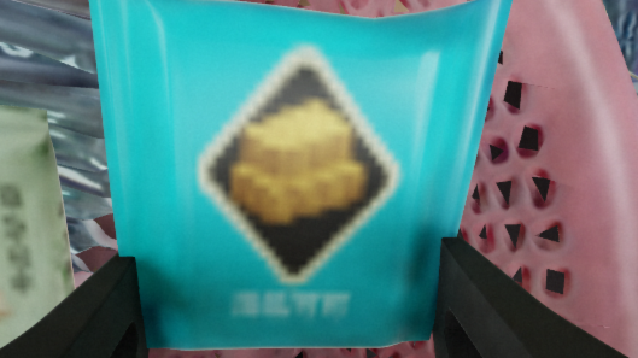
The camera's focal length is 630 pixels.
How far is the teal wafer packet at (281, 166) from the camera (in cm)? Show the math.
Physical size ~ 6.0 cm
Endpoints: (106, 153), (470, 180)
Size in the image = sqrt((470 - 106)**2 + (180 - 153)**2) = 365 px
Depth = focal length * physical size / size in the image = 630 * 6.0 / 365 = 10.4 cm
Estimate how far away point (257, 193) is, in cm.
10.0
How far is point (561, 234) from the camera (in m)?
0.166
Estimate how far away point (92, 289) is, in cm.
9.4
